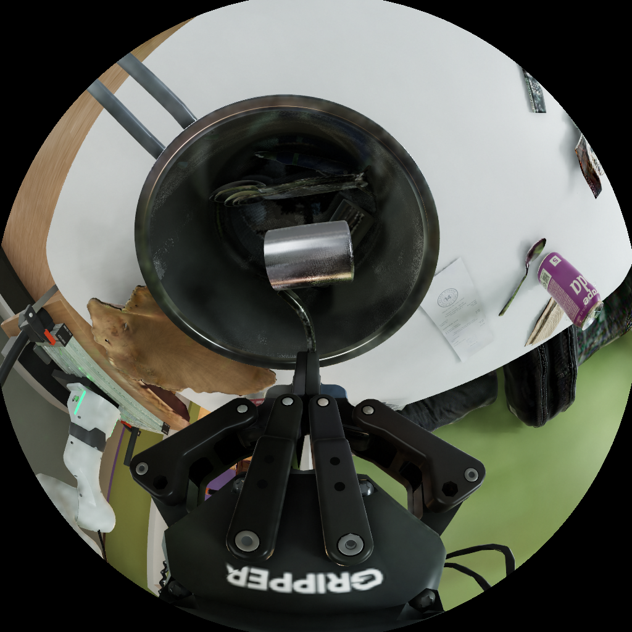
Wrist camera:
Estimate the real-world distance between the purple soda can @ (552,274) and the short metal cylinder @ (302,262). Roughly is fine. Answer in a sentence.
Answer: The direct distance between the purple soda can @ (552,274) and the short metal cylinder @ (302,262) works out to 0.37 metres.
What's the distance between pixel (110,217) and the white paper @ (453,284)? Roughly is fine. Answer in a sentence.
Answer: Taking depth into account, pixel (110,217) and the white paper @ (453,284) are 0.44 metres apart.
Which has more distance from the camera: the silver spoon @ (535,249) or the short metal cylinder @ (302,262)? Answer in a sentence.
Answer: Of the short metal cylinder @ (302,262) and the silver spoon @ (535,249), the more remote from the camera is the silver spoon.
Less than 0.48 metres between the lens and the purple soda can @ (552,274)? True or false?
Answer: true
